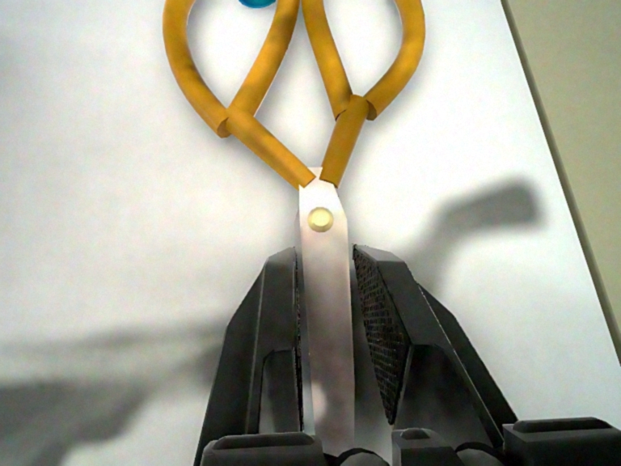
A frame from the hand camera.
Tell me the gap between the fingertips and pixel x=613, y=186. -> Something like 12 centimetres.
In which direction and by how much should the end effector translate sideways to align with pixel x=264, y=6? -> 2 centimetres left to line up with pixel x=264, y=6.
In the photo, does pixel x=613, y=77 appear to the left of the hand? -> Nope.
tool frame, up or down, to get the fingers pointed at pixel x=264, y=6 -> The gripper should go up.
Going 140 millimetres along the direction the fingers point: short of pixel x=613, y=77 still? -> Nope.
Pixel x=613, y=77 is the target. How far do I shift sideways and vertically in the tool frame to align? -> Shift 14 centimetres right and 5 centimetres up.
